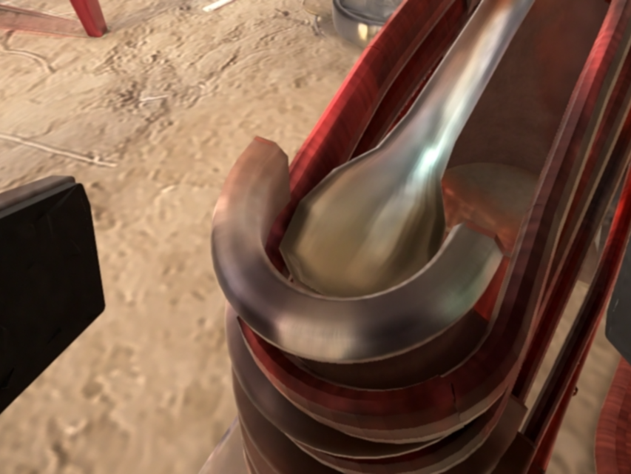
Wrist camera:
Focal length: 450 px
When the spot at pixel (384, 239) and the spot at pixel (618, 69) are compared by distance to the camera, the closer is the spot at pixel (384, 239).
Of the spot at pixel (594, 27) and the spot at pixel (253, 156), the one sitting further away is the spot at pixel (594, 27).
Measured from the camera, the closer of the spot at pixel (629, 426) and the spot at pixel (231, 178) is the spot at pixel (231, 178).
